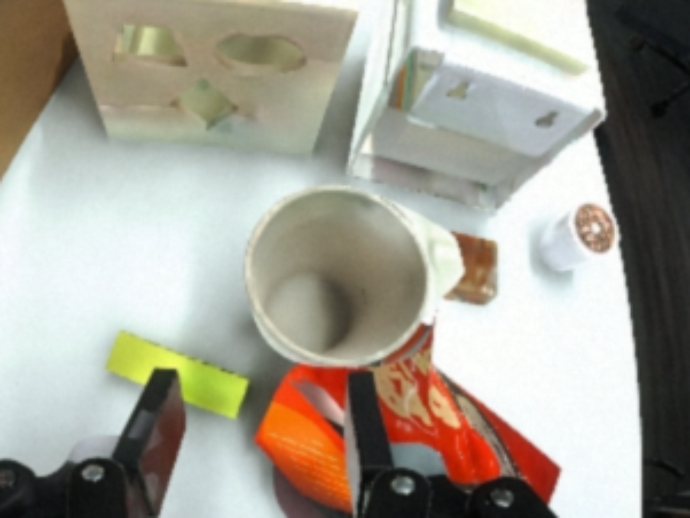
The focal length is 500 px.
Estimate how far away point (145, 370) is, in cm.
26.3
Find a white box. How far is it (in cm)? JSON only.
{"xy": [494, 113], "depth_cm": 24.3}
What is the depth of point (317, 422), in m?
0.229
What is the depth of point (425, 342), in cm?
23.3
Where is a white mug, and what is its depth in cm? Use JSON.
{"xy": [310, 294], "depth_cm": 30.5}
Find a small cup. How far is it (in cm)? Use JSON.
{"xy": [578, 241], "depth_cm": 30.1}
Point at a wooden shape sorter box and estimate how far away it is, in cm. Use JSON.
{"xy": [232, 76], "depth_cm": 26.7}
